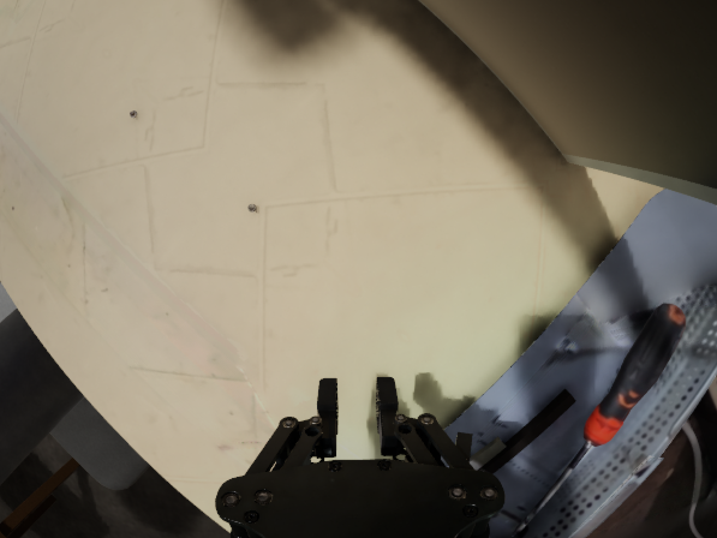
lens-to-thin black strip at (490, 462) distance: 0.220 m
lens-to-pixel (302, 284) distance: 0.220 m
lens-to-pixel (330, 174) distance: 0.214 m
lens-to-pixel (286, 525) distance: 0.096 m
lens-to-pixel (347, 142) distance: 0.213 m
lens-to-pixel (550, 330) distance: 0.216 m
